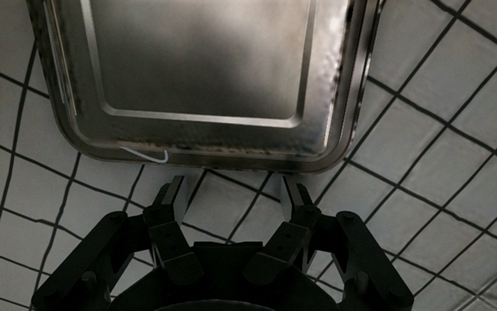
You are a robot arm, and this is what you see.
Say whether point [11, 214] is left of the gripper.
Yes
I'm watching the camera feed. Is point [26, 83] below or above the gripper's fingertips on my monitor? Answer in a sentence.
Point [26, 83] appears above the gripper's fingertips in the frame.
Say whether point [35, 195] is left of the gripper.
Yes
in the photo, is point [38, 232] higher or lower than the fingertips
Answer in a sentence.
In the photo, point [38, 232] appears lower than the fingertips.
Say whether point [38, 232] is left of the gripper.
Yes
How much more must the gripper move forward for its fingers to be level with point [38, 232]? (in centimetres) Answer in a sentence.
Depth-wise, along the approach, point [38, 232] lies in front of the fingers by 0.7 cm.
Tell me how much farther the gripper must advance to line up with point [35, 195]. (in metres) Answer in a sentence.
Point [35, 195] lies ahead of the gripper tips, along the gripper axis, by 0.005 m.
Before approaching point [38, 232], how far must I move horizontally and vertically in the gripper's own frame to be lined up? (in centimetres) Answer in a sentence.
To line the gripper up with point [38, 232] in its own frame, it should move 14.2 cm to the left and 4.0 cm down.
